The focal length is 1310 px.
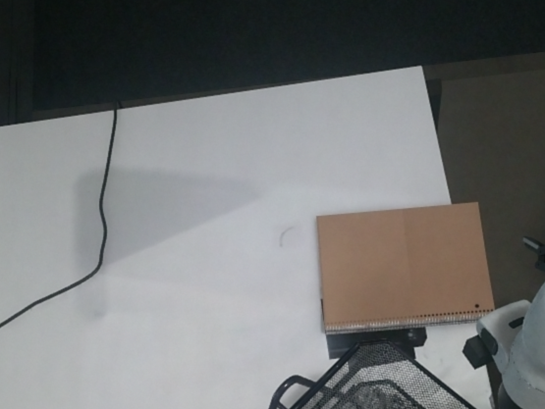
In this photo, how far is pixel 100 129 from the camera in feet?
7.186

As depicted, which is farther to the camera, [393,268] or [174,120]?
[174,120]

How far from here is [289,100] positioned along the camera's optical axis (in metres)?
2.186

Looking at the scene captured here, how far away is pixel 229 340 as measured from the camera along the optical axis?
1972 mm

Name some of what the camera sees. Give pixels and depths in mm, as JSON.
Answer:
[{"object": "spiral notebook", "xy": [365, 263], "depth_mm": 2007}]

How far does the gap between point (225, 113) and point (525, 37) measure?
3.869 feet

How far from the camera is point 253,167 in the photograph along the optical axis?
83.69 inches

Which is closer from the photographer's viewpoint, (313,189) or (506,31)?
(313,189)

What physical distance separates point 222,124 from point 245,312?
1.154ft

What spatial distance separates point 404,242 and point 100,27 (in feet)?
4.817

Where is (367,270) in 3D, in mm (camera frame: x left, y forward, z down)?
(-146, 2000, 101)

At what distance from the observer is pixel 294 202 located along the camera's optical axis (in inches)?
82.09

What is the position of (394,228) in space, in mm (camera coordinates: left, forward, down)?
(-189, 2034, 37)

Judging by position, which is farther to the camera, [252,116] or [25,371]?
[252,116]

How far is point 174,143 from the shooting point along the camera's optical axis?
7.096 ft

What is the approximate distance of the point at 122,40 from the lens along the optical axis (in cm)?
322.1

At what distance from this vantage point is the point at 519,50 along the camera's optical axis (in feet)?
10.168

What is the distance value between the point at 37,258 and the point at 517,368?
0.980m
